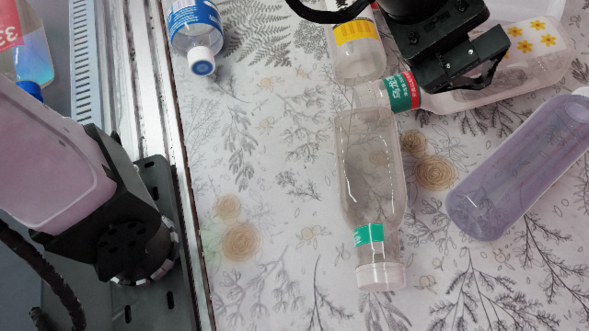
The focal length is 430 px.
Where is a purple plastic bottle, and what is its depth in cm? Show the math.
Location: (554, 153)
Edges: (503, 141), (547, 188)
Span in pixels = √((547 − 503)² + (188 − 141)²) = 64 px
Real span ≈ 5.4 cm
Distance = focal length × real span ÷ span in pixels = 430 × 5.4 ÷ 64 = 36.3 cm
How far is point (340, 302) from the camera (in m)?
0.387
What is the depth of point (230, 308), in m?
0.400
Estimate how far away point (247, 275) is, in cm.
41.2
